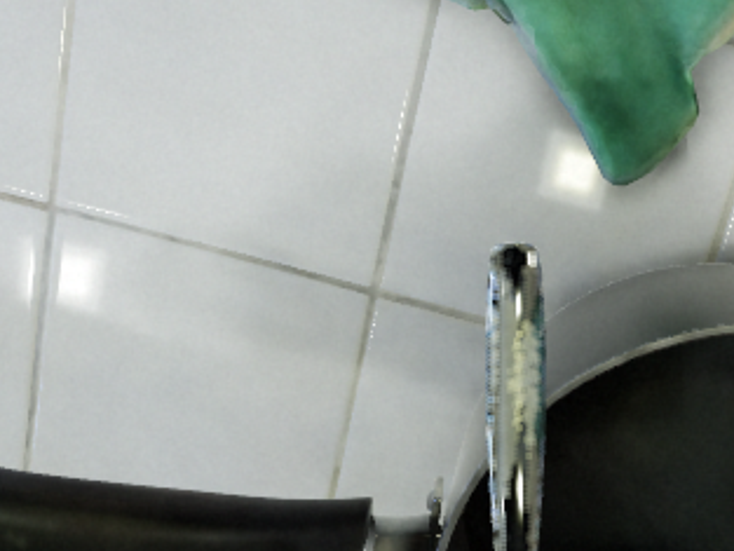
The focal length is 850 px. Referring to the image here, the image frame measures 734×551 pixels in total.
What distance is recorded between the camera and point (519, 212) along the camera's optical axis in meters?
0.290

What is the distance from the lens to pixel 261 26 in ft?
0.964

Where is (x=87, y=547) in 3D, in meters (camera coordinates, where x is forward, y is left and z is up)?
(0.214, 0.064, -0.065)

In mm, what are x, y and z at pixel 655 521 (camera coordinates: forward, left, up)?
(300, -109, -93)

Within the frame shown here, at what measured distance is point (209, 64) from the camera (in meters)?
0.299

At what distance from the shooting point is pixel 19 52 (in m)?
0.310

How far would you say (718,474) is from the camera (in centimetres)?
29.2

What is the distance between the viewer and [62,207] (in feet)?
1.049

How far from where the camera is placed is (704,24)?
0.811 feet

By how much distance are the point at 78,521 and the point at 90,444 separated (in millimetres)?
128

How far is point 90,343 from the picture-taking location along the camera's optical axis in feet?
1.077

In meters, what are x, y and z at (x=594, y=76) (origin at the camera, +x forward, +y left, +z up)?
(0.264, -0.072, 0.062)

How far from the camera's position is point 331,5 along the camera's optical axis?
288 millimetres
